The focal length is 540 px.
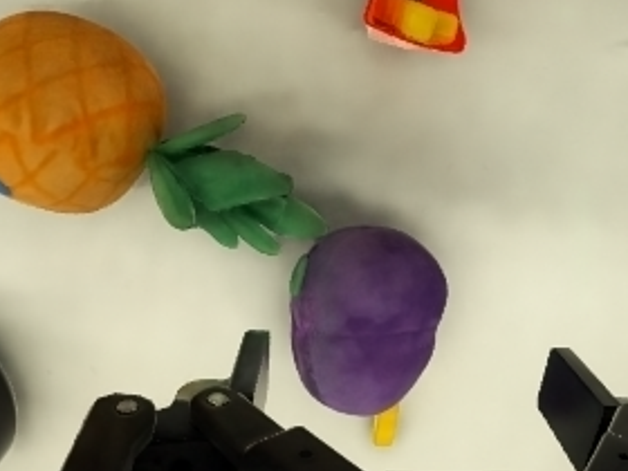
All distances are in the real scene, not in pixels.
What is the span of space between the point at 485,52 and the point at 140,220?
18.9 cm

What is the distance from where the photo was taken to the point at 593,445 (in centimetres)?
11.7

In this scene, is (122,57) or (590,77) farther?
(590,77)

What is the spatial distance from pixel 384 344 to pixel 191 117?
138mm

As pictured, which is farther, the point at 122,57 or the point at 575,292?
the point at 575,292

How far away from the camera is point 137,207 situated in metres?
0.26

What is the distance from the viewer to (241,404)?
106 mm

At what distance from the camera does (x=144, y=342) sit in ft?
0.92

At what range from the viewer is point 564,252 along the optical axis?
0.27 metres

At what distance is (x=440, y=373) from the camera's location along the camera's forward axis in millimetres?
283

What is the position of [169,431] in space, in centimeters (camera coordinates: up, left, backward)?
(-4.0, 3.0, -10.3)

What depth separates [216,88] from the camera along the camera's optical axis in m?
0.25

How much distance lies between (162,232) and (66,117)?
99 mm

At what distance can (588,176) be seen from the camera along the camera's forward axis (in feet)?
0.84

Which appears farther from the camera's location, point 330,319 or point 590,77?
point 590,77

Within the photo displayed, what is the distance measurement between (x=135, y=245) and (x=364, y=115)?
131mm

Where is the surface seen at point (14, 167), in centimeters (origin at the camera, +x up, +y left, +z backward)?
(2.8, 10.9, -17.7)
